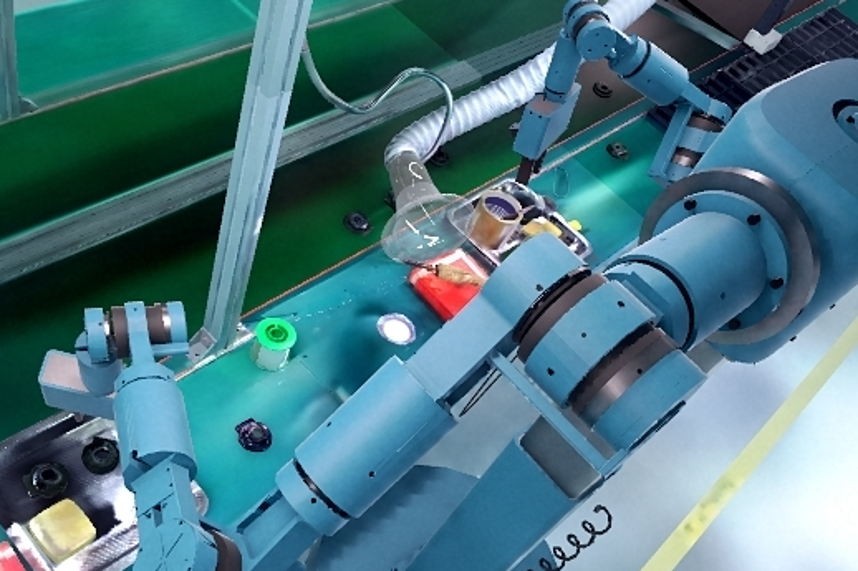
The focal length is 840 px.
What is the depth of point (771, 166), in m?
0.773
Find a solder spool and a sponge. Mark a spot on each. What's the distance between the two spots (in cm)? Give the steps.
Solder spool: pixel (270, 341), depth ≈ 132.4 cm
Sponge: pixel (68, 527), depth ≈ 110.8 cm
Offset in the image plane ≈ 35.2 cm
Depth offset = 132.4 − 110.8 = 21.6 cm
Straight-line distance = √(offset in the image plane² + depth offset²) = √(35.2² + 21.6²) = 41.3 cm
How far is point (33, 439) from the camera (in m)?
1.163
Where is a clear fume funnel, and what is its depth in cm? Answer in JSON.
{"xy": [428, 211], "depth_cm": 158.6}
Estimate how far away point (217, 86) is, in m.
1.724
